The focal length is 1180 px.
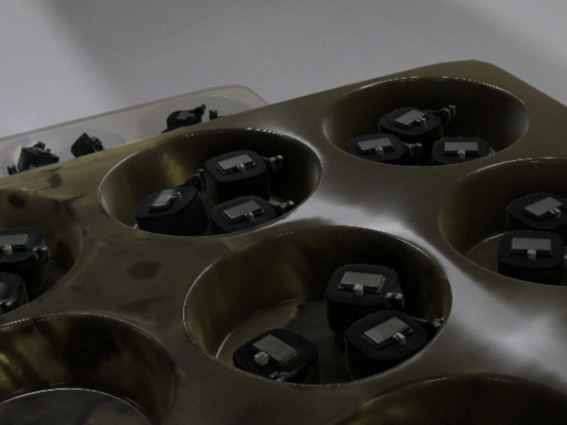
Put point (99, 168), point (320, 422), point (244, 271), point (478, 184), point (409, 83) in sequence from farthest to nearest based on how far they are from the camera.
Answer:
1. point (409, 83)
2. point (99, 168)
3. point (478, 184)
4. point (244, 271)
5. point (320, 422)

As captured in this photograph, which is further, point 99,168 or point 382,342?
point 99,168

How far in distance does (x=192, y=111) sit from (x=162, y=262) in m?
0.586

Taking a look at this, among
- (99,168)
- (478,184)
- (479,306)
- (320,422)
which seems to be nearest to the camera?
(320,422)

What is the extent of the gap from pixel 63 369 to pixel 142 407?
0.039 meters

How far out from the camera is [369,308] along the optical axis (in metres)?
0.471

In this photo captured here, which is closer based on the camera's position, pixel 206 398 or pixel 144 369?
pixel 206 398

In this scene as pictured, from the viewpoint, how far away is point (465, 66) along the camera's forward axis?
643 millimetres

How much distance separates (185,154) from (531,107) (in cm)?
17.6

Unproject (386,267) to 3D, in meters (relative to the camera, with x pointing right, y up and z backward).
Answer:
(0.043, -0.023, -0.493)

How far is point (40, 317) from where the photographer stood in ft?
1.545

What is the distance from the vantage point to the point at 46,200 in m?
0.555

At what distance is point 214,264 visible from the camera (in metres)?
0.489

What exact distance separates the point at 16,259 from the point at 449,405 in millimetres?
212

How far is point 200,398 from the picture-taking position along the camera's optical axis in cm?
41.3

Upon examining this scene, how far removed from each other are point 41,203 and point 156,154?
0.219 ft

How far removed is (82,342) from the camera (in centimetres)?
47.1

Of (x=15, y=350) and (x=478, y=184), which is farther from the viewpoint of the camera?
(x=478, y=184)

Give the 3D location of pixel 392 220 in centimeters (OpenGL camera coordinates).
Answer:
(4.7, -0.3, -50.4)

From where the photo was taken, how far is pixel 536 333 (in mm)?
428

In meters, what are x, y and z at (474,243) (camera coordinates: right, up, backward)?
(0.088, -0.014, -0.542)

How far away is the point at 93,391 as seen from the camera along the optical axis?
0.475 m
